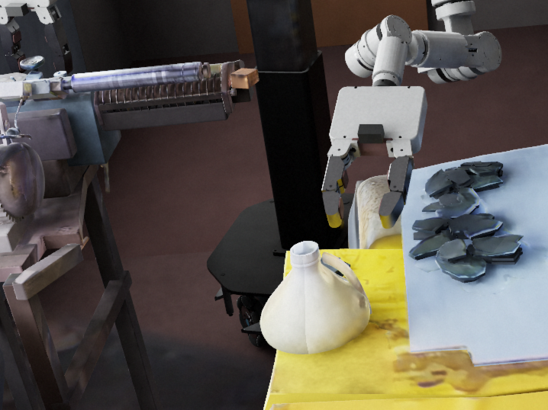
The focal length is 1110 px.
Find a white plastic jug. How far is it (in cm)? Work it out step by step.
Location: (314, 295)
Edges: (298, 354), (341, 260)
Size in pixels = √((341 − 298)² + (354 − 260)²) = 103 px
Physical size ≈ 15.0 cm
Distance from the camera = focal length × physical size / size in pixels = 1110 × 15.0 / 103 = 161.7 cm
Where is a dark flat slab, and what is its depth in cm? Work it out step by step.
Location: (428, 225)
Edges: (412, 226), (443, 226)
Size in pixels = 443 − 412 = 31 px
Physical size ≈ 5.3 cm
Distance from the camera = focal length × physical size / size in pixels = 1110 × 5.3 / 31 = 189.8 cm
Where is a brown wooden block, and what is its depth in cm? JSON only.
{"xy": [241, 78], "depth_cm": 210.0}
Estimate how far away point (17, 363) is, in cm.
257.7
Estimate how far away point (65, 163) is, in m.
2.186
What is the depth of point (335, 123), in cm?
190.7
